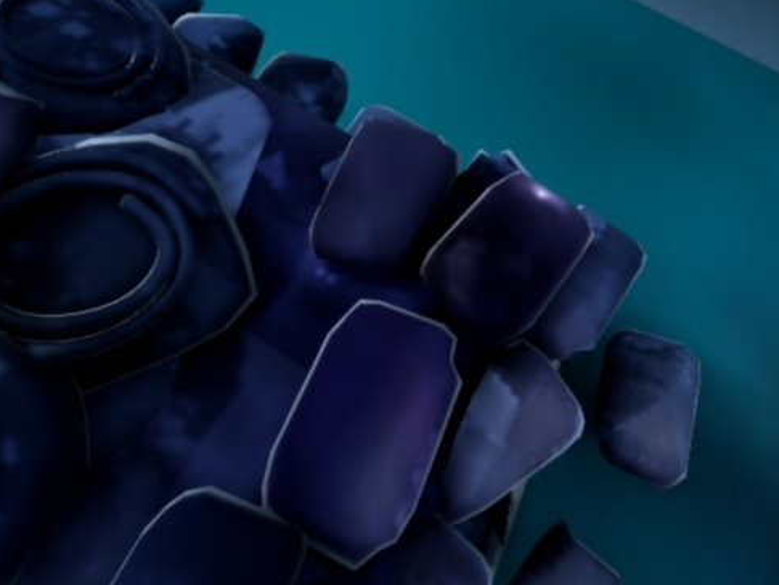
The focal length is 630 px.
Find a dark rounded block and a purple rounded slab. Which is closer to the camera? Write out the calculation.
Dark rounded block: at (505, 282), depth ≈ 24.3 cm
Purple rounded slab: at (330, 439), depth ≈ 20.7 cm
Compare the depths: 20.7 < 24.3
Closer to the camera: purple rounded slab
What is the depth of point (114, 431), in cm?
22.4
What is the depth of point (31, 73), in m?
0.255
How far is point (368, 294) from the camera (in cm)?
26.5
